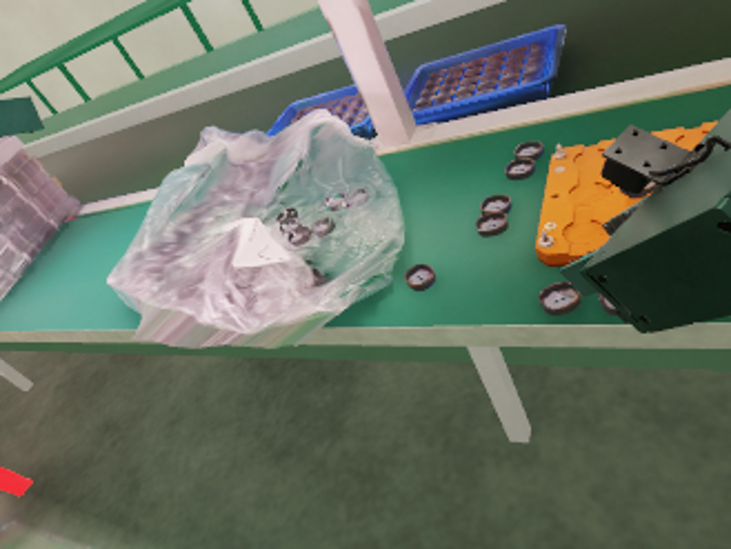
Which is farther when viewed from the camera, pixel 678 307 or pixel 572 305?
pixel 572 305

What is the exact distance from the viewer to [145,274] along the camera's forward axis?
618 mm

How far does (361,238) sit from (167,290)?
22.3 cm

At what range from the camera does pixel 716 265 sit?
20.3cm

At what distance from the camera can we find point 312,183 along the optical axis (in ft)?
2.249

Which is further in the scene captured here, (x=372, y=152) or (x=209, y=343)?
(x=372, y=152)

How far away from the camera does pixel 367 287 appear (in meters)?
0.481

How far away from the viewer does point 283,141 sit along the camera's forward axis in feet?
2.291

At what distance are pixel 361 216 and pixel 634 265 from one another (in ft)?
1.278

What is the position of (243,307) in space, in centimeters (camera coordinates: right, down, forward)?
(-12.5, 3.4, 53.0)

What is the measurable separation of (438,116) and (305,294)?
378 millimetres

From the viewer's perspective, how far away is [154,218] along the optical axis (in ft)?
2.172

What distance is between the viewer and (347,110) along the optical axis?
2.944ft

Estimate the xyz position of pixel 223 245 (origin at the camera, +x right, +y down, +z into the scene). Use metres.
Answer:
(-0.156, -0.031, 0.573)

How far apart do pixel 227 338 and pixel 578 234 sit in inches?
13.41

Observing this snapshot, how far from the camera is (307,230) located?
2.036 feet

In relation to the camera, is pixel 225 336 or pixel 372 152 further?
pixel 372 152
